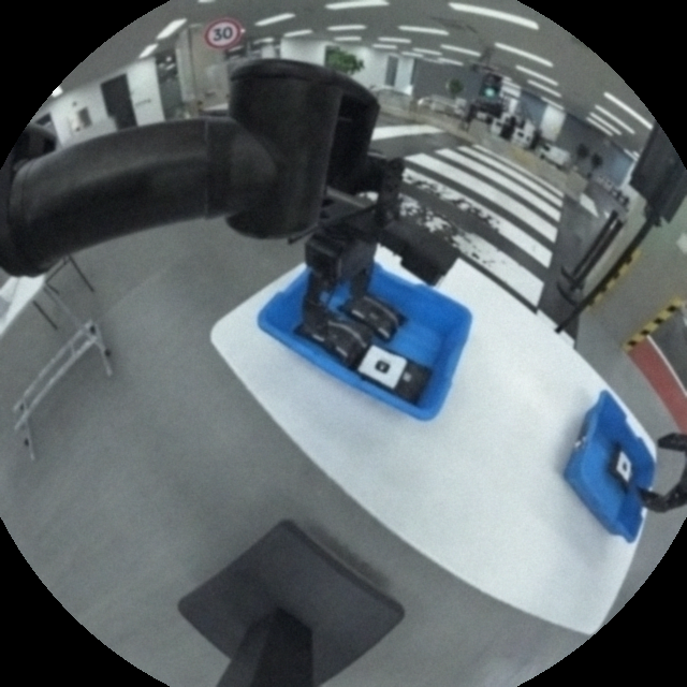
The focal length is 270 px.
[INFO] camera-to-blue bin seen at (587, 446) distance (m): 0.312
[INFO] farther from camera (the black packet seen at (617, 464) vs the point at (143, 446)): point at (143, 446)
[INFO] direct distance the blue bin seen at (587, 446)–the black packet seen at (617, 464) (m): 0.207
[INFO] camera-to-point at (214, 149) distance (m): 0.105
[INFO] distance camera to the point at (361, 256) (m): 0.295
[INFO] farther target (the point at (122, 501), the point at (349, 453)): point at (122, 501)
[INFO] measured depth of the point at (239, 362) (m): 0.451
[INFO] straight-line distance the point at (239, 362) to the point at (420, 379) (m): 0.316
